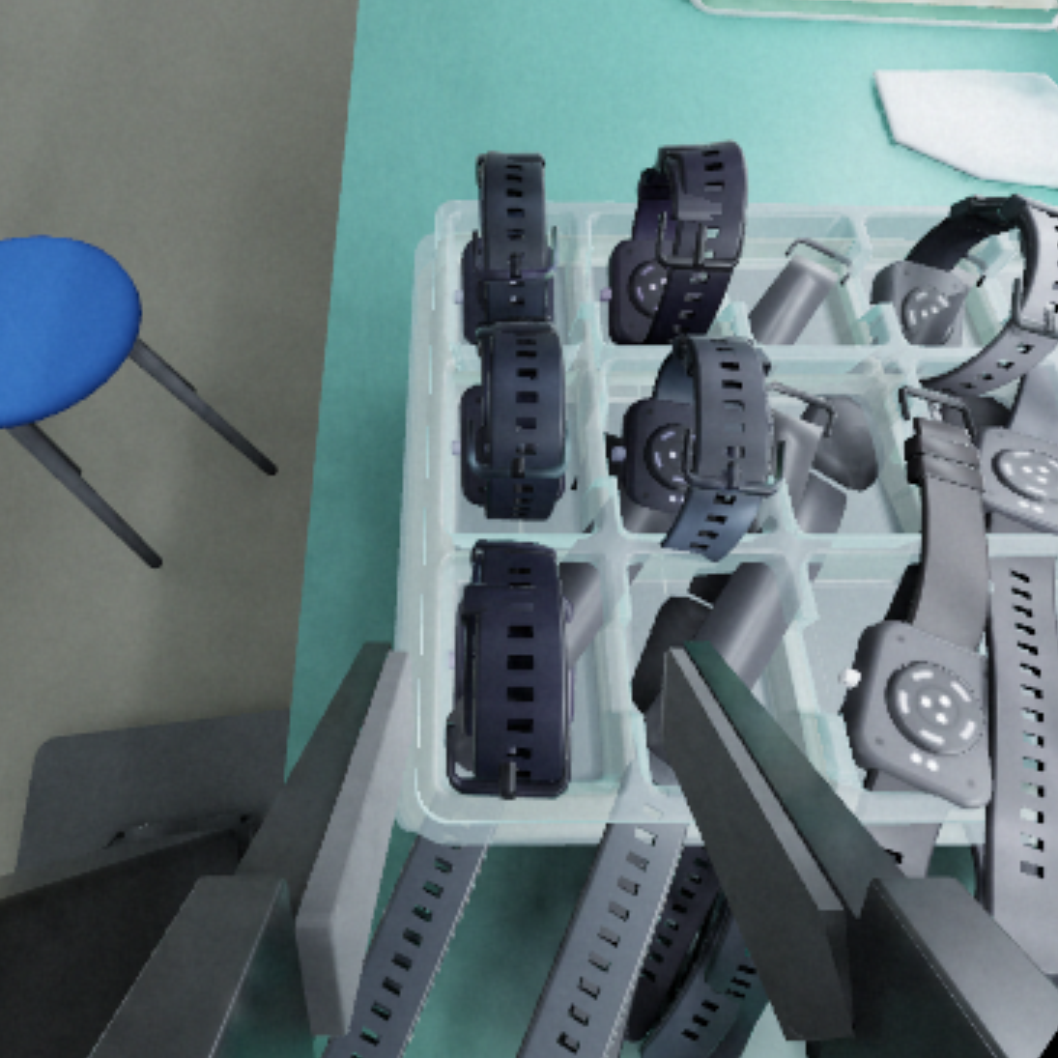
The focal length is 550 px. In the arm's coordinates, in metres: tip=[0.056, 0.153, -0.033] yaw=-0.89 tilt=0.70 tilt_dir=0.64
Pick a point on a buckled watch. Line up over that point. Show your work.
Buckled watch: pixel (711, 192)
Spot straight below the gripper: (520, 703)
Gap right in the image ≈ 0.060 m
Gap up in the image ≈ 0.150 m
Image right, in the arm's axes = (cos(yaw), sin(yaw)) = (cos(-0.89), sin(-0.89)) = (0.629, -0.777)
Image up, in the arm's axes = (-sin(yaw), cos(yaw)) = (0.777, 0.629)
Move = gap right · image right + gap up · image up = 0.060 · (0.629, -0.777) + 0.150 · (0.777, 0.629) = (0.154, 0.048) m
New position = tip + move = (0.056, 0.153) + (0.154, 0.048) = (0.210, 0.201) m
Length of the move = √(0.154² + 0.048²) = 0.161 m
Lined up to begin with (within 0.02 m)? 0.161 ≥ 0.02, so no
